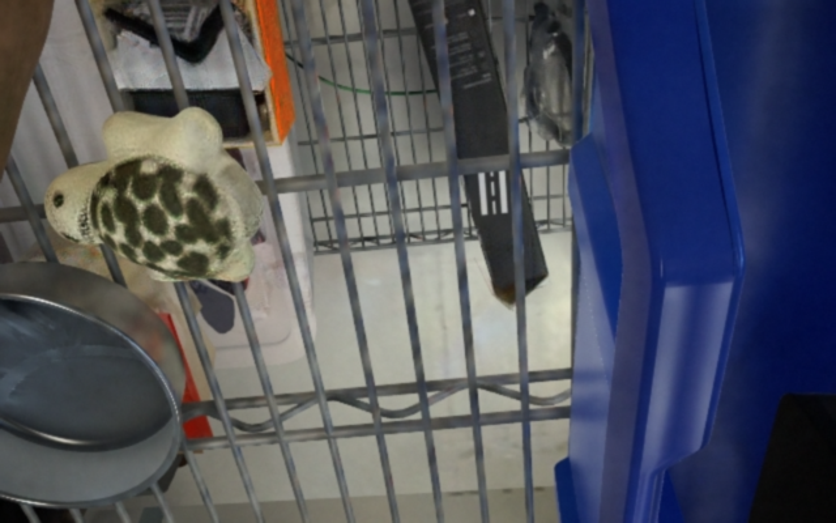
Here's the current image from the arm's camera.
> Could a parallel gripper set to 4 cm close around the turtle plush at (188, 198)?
No
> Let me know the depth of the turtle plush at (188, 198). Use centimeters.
20.0 cm
